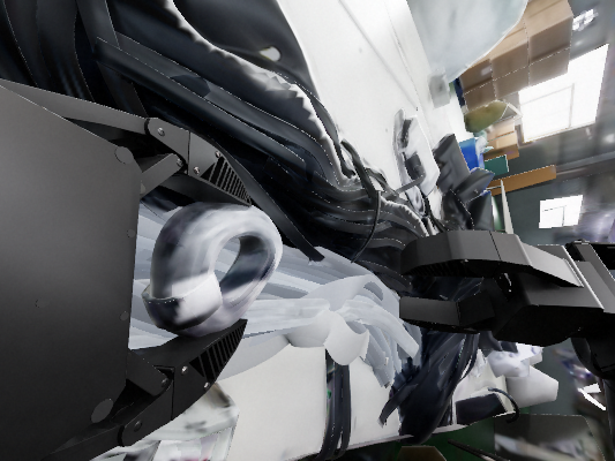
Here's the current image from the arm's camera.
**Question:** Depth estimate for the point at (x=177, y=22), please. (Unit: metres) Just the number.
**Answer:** 0.242

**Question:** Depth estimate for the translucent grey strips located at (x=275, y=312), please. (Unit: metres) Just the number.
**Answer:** 0.301

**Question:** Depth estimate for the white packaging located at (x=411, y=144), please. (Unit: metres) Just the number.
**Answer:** 0.770

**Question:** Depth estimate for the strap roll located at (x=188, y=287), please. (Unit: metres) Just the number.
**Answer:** 0.125

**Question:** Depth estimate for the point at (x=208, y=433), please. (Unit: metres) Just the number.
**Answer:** 0.211

